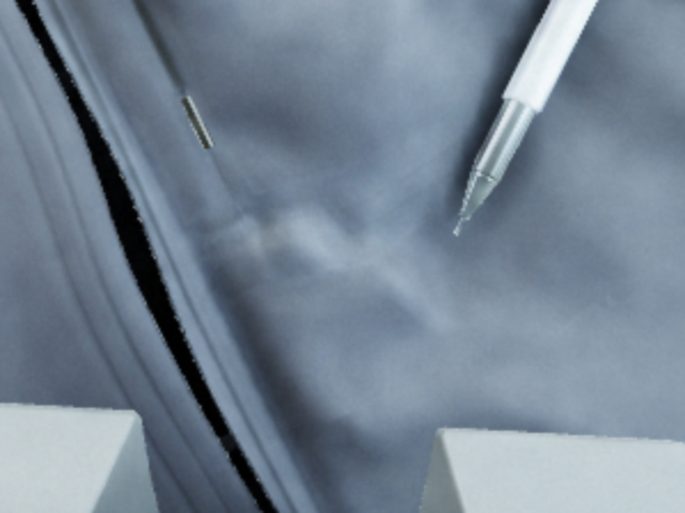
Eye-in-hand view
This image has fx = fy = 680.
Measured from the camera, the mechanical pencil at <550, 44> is 16 centimeters away.
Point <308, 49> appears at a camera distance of 15 centimeters.
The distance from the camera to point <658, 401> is 17 centimeters.
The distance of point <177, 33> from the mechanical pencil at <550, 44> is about 9 centimeters.
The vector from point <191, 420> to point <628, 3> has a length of 15 centimeters.
